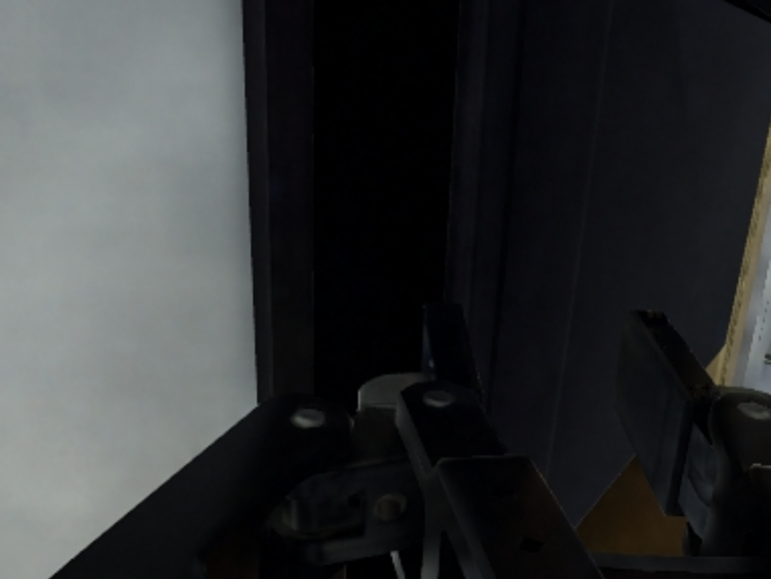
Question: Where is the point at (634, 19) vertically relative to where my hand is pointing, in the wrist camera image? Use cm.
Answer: up 5.5cm

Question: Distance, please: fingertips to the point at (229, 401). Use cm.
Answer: around 7.9cm

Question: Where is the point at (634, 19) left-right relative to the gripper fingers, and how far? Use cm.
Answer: right 4.5cm

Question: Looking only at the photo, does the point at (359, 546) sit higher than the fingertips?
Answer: no

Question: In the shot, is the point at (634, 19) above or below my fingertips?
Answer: above

